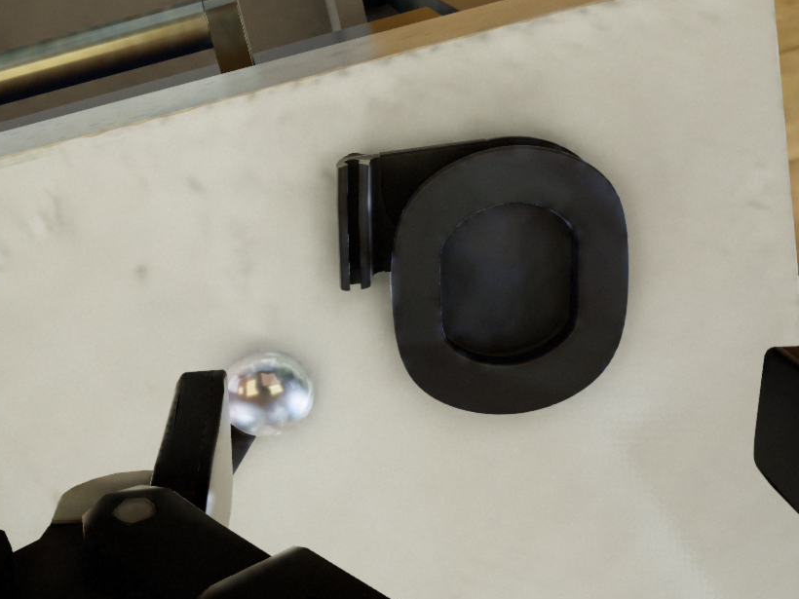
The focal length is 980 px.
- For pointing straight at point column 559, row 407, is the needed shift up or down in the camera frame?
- Down
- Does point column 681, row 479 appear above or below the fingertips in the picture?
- Below
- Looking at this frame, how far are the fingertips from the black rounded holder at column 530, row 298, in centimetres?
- 6.0 cm
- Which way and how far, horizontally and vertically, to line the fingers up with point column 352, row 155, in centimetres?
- Left: 1.6 cm; up: 2.4 cm
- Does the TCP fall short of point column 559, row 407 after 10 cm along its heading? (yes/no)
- No
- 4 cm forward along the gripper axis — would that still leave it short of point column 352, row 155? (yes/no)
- Yes
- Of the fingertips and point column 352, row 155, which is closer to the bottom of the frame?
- The fingertips
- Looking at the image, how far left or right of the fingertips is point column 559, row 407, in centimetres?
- Right: 3.7 cm
